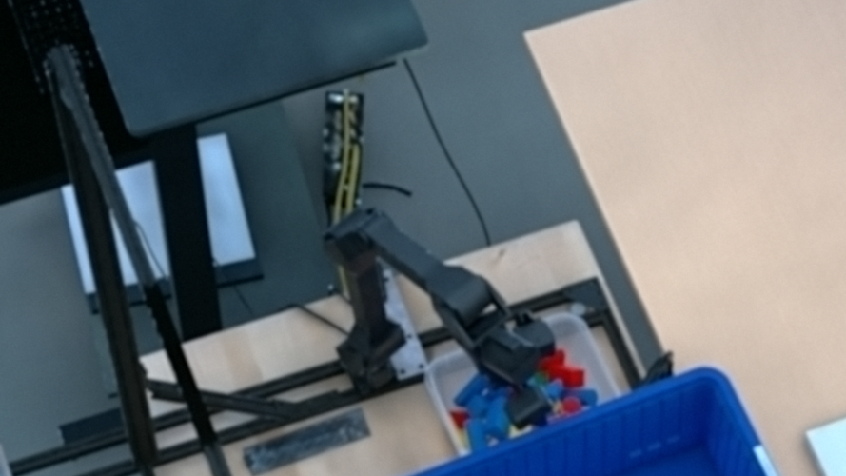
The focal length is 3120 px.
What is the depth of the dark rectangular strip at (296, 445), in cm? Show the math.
Physical size: about 19.3 cm
Edges: (245, 463), (366, 421)
Size in the image = sqrt((366 - 245)^2 + (463 - 421)^2) = 128 px
Distance from the camera = focal length * physical size / size in the image = 3120 * 19.3 / 128 = 470.4 cm
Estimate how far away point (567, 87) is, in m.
5.007
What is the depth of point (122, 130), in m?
4.785
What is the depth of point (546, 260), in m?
4.852
